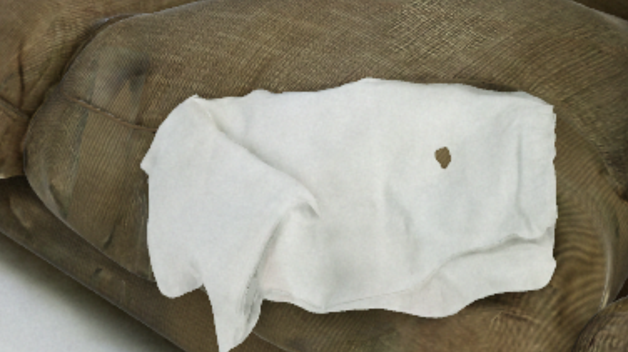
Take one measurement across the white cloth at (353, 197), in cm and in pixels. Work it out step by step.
Physical size ≈ 18.1 cm
Edges: (342, 85), (364, 308)
Size in pixels = √((364 - 342)² + (308 - 85)²) = 224 px
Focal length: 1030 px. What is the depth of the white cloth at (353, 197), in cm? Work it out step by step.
Depth = focal length · physical size / size in pixels = 1030 · 18.1 / 224 = 83.2 cm
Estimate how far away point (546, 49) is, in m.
0.879
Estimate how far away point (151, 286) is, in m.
0.961
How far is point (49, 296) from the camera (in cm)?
106.6
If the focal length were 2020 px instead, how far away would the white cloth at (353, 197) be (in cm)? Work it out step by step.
Depth = focal length · physical size / size in pixels = 2020 · 18.1 / 224 = 163.2 cm
